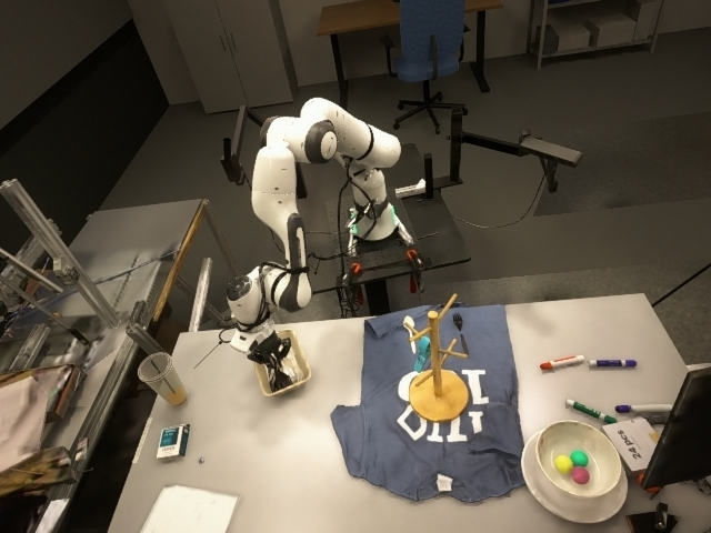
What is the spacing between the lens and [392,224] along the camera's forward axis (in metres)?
1.699

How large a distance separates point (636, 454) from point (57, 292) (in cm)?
191.5

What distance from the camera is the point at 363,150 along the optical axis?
1.408 m

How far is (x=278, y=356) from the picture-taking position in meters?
1.400

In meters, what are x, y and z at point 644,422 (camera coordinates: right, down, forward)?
(0.709, 0.382, 1.161)

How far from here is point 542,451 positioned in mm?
1138

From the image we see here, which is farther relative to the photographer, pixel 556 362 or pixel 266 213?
pixel 556 362

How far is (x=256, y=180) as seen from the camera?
1.170 metres

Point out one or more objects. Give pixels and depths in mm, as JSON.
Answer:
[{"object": "beige food tray", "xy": [306, 368], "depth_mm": 1412}, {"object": "small box", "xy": [177, 441], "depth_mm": 1320}, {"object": "wooden mug tree", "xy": [437, 405], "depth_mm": 1287}, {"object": "white bowl", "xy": [587, 434], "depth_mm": 1135}, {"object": "plastic cup", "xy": [170, 392], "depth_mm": 1369}]

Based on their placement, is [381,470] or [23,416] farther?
[23,416]

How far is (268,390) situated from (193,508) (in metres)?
0.350

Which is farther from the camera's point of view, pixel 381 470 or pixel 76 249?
pixel 76 249

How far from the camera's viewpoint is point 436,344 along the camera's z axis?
1148mm

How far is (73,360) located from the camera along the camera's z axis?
1.632 m

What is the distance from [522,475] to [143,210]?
2025 millimetres

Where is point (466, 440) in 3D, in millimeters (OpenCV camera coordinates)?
(284, 446, 1216)

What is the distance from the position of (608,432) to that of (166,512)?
3.655 feet

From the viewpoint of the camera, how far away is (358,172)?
1.545m
